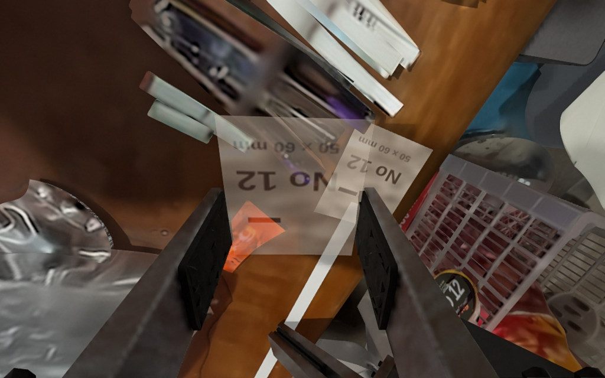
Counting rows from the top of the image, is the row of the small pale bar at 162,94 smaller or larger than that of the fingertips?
Smaller

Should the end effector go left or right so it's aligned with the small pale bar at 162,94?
Left

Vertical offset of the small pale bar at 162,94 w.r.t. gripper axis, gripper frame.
43 mm up

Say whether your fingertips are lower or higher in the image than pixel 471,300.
Higher

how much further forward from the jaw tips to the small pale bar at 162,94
36 mm

